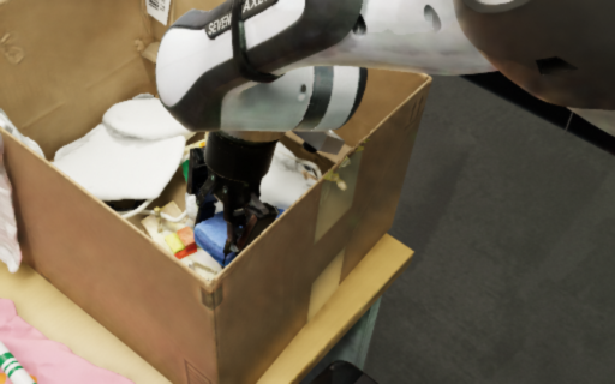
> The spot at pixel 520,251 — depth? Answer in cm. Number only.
186.7
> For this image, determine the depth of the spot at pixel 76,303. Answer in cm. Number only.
79.3
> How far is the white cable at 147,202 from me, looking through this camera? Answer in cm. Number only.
85.5
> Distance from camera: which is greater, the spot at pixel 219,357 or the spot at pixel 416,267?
spot at pixel 416,267
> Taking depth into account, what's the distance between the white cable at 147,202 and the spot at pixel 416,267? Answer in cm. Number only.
109.8
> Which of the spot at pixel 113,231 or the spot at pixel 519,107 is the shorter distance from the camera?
spot at pixel 113,231
